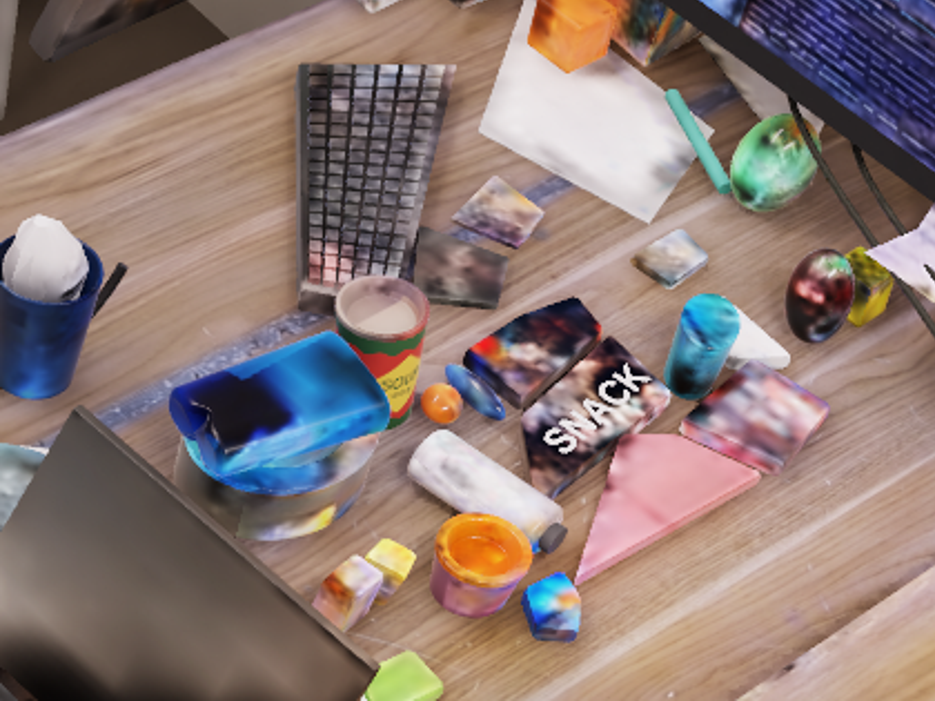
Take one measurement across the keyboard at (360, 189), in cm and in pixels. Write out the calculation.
Physical span ≈ 9.6 cm
Opposite edges: (296, 189), (425, 191)
Apparent span = sqrt((425 - 296)^2 + (191 - 189)^2) = 129 px
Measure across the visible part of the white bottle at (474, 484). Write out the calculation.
Physical span ≈ 11.7 cm
Opposite edges: (418, 447), (561, 542)
Apparent span = sqrt((561 - 418)^2 + (542 - 447)^2) = 172 px
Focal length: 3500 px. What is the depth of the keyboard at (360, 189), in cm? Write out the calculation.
Depth = focal length * physical span / apparent span = 3500 * 9.6 / 129 = 260.5 cm
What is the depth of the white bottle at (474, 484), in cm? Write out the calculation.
Depth = focal length * physical span / apparent span = 3500 * 11.7 / 172 = 238.1 cm
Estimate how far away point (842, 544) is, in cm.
243.1
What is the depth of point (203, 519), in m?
2.09
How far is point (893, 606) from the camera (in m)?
2.23
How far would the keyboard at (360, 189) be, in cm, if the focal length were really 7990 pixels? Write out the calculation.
Depth = focal length * physical span / apparent span = 7990 * 9.6 / 129 = 594.6 cm
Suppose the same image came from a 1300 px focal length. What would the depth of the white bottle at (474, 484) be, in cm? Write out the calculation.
Depth = focal length * physical span / apparent span = 1300 * 11.7 / 172 = 88.4 cm
